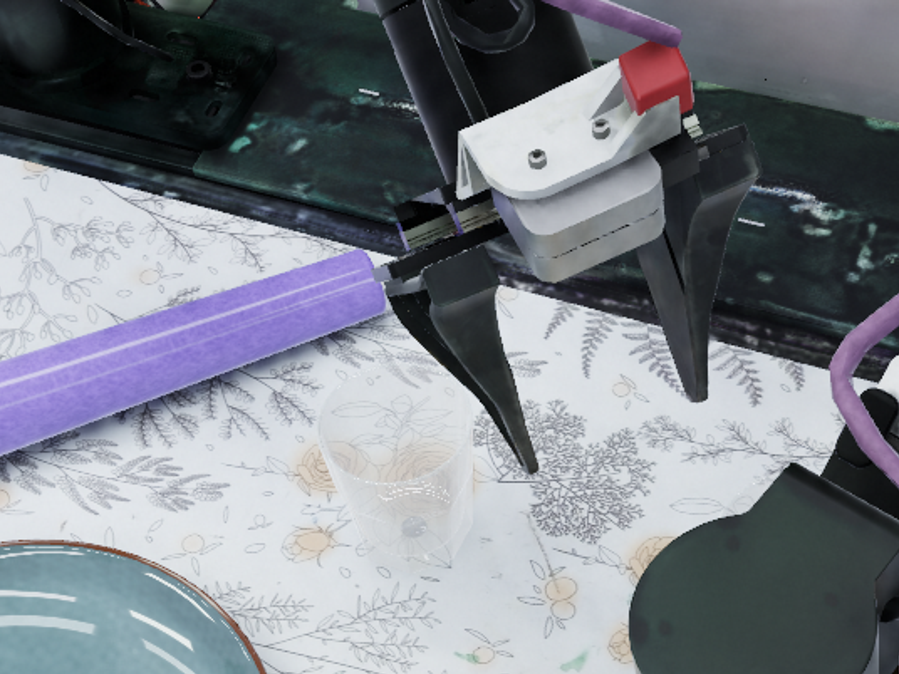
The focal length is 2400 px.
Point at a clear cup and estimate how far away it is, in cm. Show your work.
Location: (391, 430)
Opposite edges: (371, 365), (448, 559)
Size in the image = √((448 - 371)² + (559 - 365)²) = 209 px
Physical size ≈ 8.4 cm
Distance = focal length × physical size / size in the image = 2400 × 8.4 / 209 = 96.5 cm
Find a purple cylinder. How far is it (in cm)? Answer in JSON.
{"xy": [222, 329], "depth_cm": 100.5}
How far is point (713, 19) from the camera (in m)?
1.144
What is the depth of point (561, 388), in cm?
101.0
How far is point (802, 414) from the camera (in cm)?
99.3
